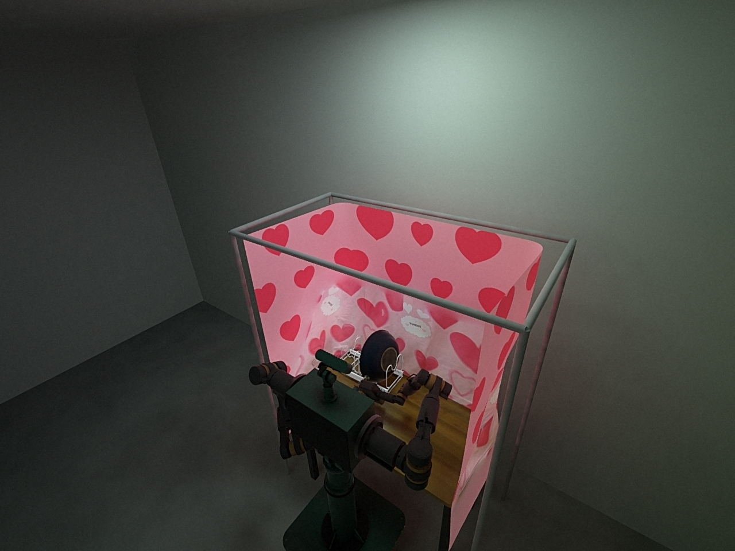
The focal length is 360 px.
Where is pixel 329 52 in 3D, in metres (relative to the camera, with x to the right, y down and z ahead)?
(-0.206, -1.202, 1.925)

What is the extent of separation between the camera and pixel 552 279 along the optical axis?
1092mm

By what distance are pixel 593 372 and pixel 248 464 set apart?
2.225m

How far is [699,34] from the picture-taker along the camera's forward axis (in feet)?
3.701

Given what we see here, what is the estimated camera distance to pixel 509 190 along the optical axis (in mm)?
1669

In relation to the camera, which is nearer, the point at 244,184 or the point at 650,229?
the point at 650,229

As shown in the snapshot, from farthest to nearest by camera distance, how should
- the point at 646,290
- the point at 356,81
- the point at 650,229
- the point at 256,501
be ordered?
the point at 256,501 > the point at 356,81 > the point at 646,290 > the point at 650,229

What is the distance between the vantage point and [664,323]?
4.988 feet

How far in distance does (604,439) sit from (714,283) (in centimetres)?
101.5

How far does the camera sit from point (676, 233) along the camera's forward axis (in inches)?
53.95

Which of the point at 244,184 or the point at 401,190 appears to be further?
the point at 244,184

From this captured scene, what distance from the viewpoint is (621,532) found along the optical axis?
2034 millimetres

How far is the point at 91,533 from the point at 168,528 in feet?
1.481

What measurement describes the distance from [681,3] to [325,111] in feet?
5.184

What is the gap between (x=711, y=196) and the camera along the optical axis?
126.7 centimetres

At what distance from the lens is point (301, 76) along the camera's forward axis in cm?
209.7

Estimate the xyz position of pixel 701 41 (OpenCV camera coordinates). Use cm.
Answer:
(105.8, -74.3, 113.1)
